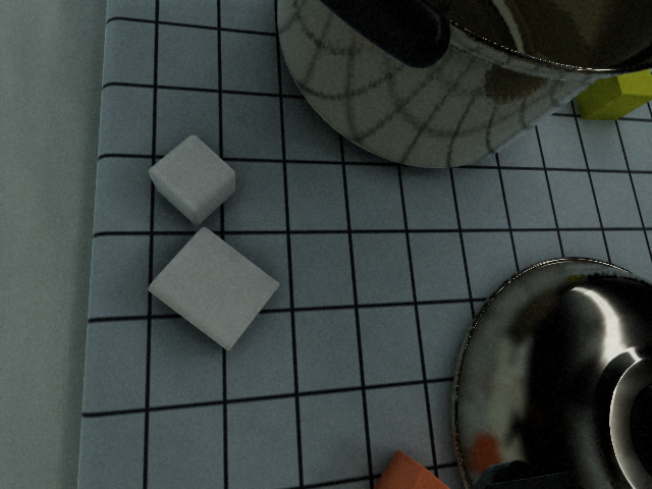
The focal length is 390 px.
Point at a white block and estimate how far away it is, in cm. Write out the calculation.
Location: (210, 264)
Edges: (174, 256), (254, 318)
Apparent size = √((254 - 174)² + (318 - 256)²) = 101 px
Actual size ≈ 5.0 cm
Depth = focal length × actual size / apparent size = 390 × 5.0 / 101 = 19.3 cm
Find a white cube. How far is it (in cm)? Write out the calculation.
Location: (189, 182)
Edges: (168, 152), (220, 204)
Apparent size = √((220 - 168)² + (204 - 152)²) = 74 px
Actual size ≈ 3.8 cm
Depth = focal length × actual size / apparent size = 390 × 3.8 / 74 = 20.0 cm
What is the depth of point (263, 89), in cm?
25.6
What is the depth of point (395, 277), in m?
0.245
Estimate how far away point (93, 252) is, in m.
0.215
